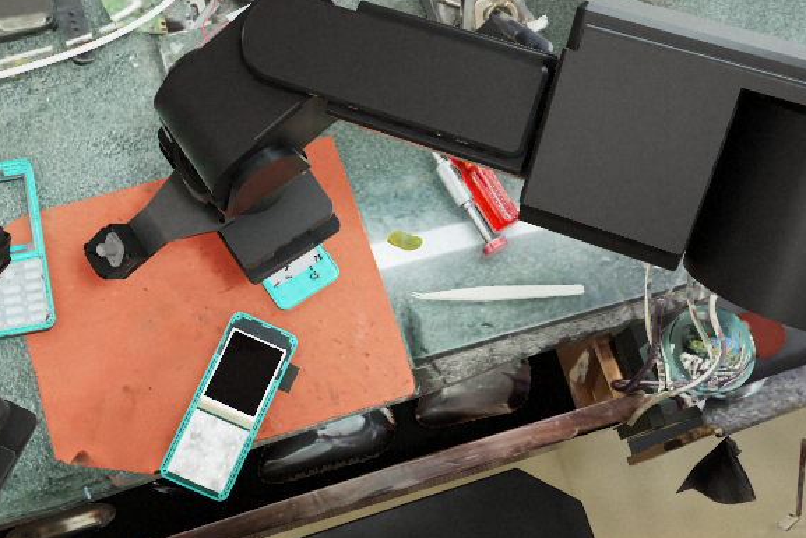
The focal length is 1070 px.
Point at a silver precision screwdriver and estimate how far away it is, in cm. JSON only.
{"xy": [444, 169], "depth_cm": 78.5}
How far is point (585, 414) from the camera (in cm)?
80.6
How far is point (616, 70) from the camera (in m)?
0.455
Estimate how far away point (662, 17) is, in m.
0.467
